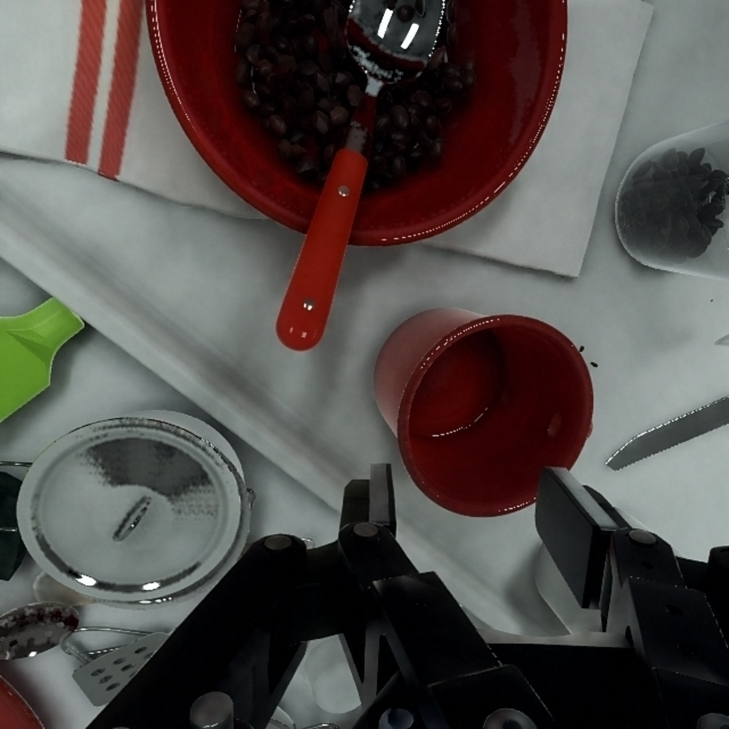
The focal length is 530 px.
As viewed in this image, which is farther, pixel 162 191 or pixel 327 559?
pixel 162 191

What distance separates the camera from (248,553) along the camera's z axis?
0.357 ft

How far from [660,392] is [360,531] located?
295mm

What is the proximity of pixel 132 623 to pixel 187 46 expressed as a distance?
301 millimetres

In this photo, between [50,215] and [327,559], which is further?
[50,215]

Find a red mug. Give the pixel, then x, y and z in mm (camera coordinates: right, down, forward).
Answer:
[514, 406], at (83, 23, 296)

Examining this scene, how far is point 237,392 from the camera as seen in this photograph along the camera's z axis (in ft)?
0.90

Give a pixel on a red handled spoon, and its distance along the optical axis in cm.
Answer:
(404, 42), 24.8 cm

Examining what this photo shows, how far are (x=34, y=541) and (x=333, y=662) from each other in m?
0.15

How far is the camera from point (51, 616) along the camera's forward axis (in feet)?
0.97

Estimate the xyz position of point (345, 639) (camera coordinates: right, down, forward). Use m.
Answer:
(-0.004, 0.059, 0.114)

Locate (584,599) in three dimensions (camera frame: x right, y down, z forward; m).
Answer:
(0.053, 0.056, 0.128)

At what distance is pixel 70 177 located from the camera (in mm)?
248

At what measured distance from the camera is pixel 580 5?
0.890 feet

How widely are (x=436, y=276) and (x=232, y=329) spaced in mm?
114

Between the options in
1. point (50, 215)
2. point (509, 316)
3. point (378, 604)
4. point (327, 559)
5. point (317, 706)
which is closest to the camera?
point (378, 604)

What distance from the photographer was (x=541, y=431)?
26.7 cm

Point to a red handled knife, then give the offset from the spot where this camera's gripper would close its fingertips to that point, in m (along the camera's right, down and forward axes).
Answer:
(640, 443), offset (0.147, 0.011, 0.179)

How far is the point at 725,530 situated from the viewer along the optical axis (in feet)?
1.24

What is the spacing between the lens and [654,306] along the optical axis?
0.33m
